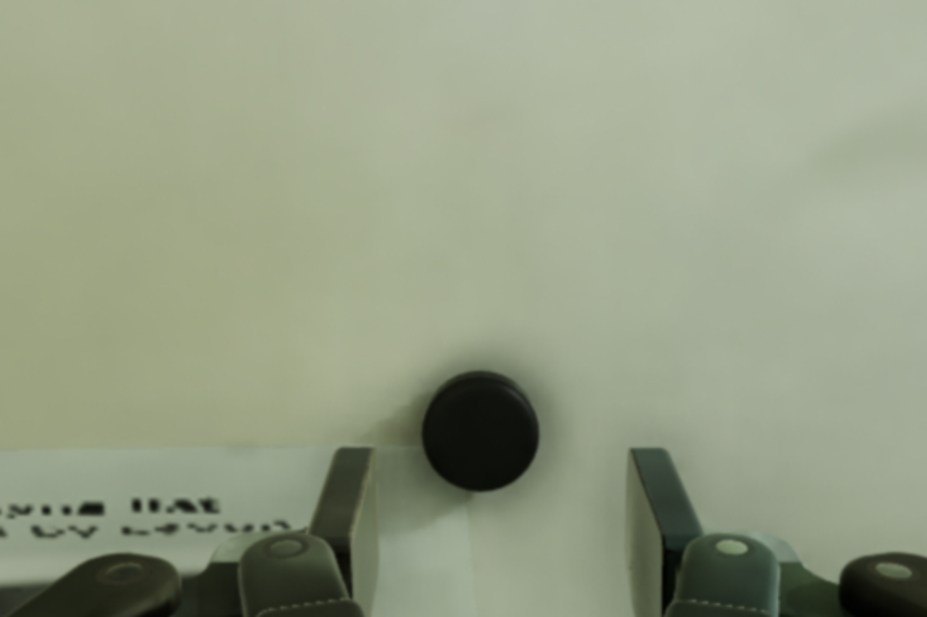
How far must the arm move sideways so the gripper is aligned with the black disc located at (x=478, y=446)?
Answer: It's 0.4cm left.
Does the ray from the fingers go within 3.5cm of the spot at pixel (x=495, y=135)? True or false?
Answer: False
What is the vertical displacement of the black disc located at (x=478, y=446) from the gripper axis in the end effector's frame?
Answer: It's 0.5cm up.
Which way should you move, and how far in each direction, so you point directly at the spot at pixel (x=274, y=164)?
Answer: 4.0cm left and 5.5cm up.
How far ahead along the tool axis is the black disc located at (x=478, y=446) from the TCP?
Answer: 1.3cm from the fingertips.
Measured only along the gripper's pointing direction, how far away from the fingertips is the spot at pixel (x=495, y=135)?
Answer: Something like 2.0cm.
